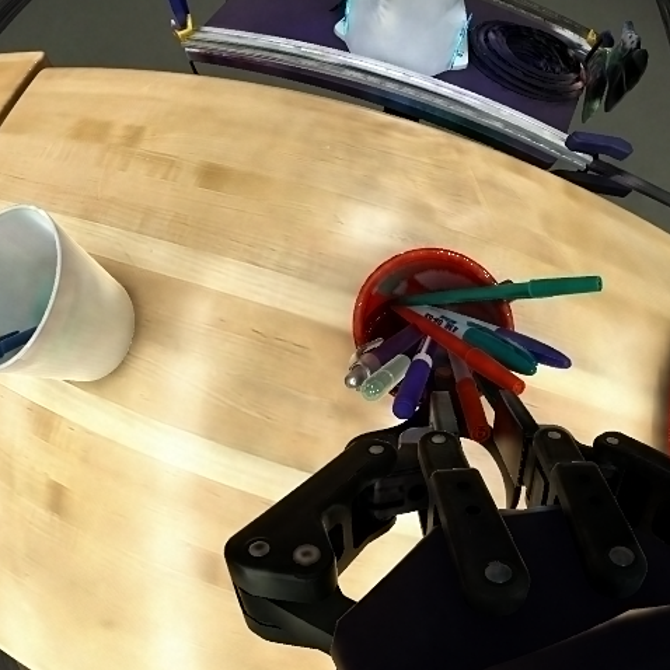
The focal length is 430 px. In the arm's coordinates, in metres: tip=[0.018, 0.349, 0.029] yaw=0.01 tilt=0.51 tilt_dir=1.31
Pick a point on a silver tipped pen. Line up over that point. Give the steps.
Silver tipped pen: at (358, 372)
Going straight down, the gripper lands at: (456, 413)
Gap right in the image ≈ -0.044 m
Gap up in the image ≈ 0.018 m
Image right, in the arm's axes = (cos(yaw), sin(yaw)) = (cos(0.01), sin(0.01)) = (1.000, 0.010)
Image up, in the arm's axes = (-sin(yaw), cos(yaw)) = (-0.010, 1.000)
Move = gap right × image right + gap up × image up = -0.044 × (1.000, 0.010) + 0.018 × (-0.010, 1.000) = (-0.044, 0.018) m
Goal = tip + move = (0.018, 0.349) + (-0.044, 0.018) = (-0.026, 0.367) m
Distance to move = √((-0.044)² + 0.018²) = 0.048 m
Lined up already (within 0.02 m)? 0.048 ≥ 0.02, so no
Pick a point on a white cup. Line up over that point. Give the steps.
White cup: at (41, 288)
Going straight down, the gripper lands at: (456, 413)
Gap right in the image ≈ -0.282 m
Gap up in the image ≈ 0.084 m
Image right, in the arm's axes = (cos(yaw), sin(yaw)) = (cos(0.01), sin(0.01)) = (1.000, 0.010)
Image up, in the arm's axes = (-sin(yaw), cos(yaw)) = (-0.010, 1.000)
Move = gap right × image right + gap up × image up = -0.282 × (1.000, 0.010) + 0.084 × (-0.010, 1.000) = (-0.283, 0.081) m
Goal = tip + move = (0.018, 0.349) + (-0.283, 0.081) = (-0.265, 0.430) m
Distance to move = √((-0.283)² + 0.081²) = 0.294 m
Lined up already (within 0.02 m)? 0.294 ≥ 0.02, so no
